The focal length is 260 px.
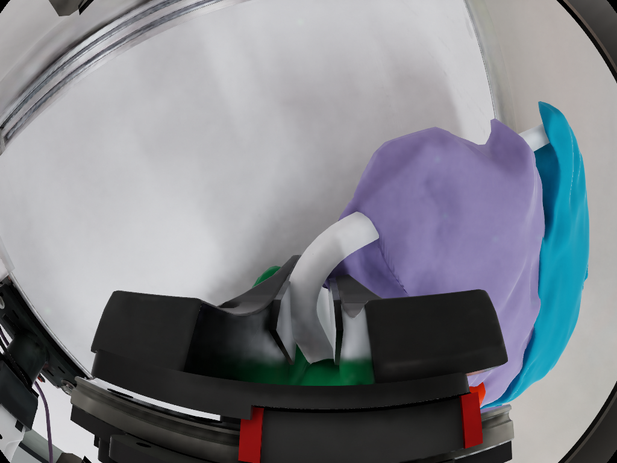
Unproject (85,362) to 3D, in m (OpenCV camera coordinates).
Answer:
(-0.333, 0.195, 0.251)

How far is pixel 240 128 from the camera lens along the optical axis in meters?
0.22

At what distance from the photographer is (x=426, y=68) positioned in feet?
0.77

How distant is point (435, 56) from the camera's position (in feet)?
0.76

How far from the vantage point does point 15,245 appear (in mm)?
175

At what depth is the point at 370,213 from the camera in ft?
0.32

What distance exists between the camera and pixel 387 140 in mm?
254

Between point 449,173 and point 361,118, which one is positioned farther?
point 361,118

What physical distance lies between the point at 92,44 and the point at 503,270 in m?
0.42

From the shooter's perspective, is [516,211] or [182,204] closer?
[516,211]

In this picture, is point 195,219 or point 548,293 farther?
point 195,219

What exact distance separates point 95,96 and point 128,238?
0.15 m

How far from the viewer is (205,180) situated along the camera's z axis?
0.22 m

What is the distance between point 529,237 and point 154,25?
35.5 centimetres

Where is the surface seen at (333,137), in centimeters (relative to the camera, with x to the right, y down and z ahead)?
(2.4, -9.1, 24.0)

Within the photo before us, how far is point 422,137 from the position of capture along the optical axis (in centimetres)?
8.9

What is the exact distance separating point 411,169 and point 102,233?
0.28 meters

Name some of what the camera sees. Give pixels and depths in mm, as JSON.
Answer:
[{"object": "light grey curved band", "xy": [319, 347], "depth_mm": 114}]
